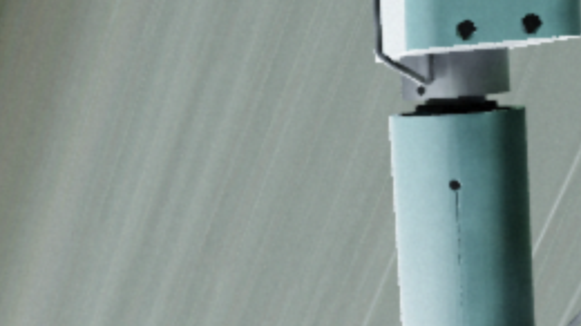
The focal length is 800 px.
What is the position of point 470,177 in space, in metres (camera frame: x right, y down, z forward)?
(0.059, 0.005, 0.270)

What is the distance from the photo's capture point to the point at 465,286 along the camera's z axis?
0.274 m

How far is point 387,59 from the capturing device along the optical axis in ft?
0.895

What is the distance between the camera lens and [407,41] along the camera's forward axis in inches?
8.62

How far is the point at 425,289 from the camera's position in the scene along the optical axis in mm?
281

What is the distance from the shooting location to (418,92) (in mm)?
278

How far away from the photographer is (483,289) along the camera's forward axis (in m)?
0.274

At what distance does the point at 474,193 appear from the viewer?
0.270 metres

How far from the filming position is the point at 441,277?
0.907 ft

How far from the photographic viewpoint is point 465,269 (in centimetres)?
27.3
